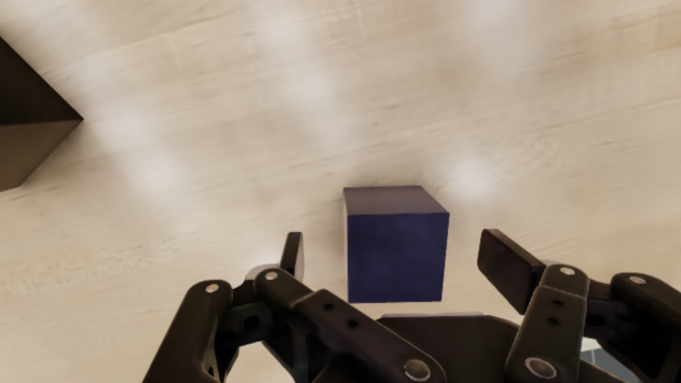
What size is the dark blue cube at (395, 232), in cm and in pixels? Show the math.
Actual span ≈ 6.6 cm
Opposite edges: (395, 186), (397, 302)
Span in pixels = √((397 - 395)² + (302 - 186)²) = 116 px
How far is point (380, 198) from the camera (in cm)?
17.4
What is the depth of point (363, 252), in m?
0.155
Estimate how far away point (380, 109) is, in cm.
18.3
